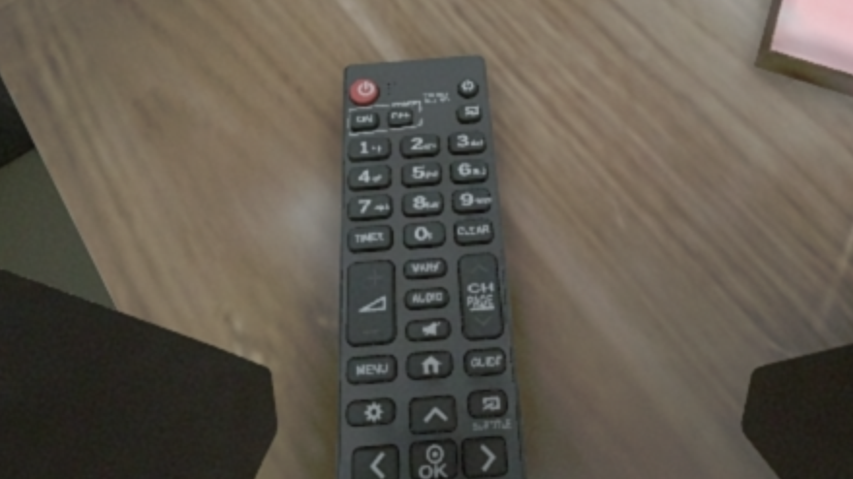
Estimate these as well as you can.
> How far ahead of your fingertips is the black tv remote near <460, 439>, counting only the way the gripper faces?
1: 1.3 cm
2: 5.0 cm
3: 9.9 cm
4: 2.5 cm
4
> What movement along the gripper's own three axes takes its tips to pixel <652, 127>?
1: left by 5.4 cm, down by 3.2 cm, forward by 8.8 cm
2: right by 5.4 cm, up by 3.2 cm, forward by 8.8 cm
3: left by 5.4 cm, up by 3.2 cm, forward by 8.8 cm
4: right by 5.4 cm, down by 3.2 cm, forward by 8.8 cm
2
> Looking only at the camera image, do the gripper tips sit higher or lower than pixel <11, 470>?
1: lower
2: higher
2
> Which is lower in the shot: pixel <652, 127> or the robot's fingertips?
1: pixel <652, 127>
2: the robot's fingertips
2
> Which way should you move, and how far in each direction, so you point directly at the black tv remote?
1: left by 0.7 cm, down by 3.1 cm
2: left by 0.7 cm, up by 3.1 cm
1
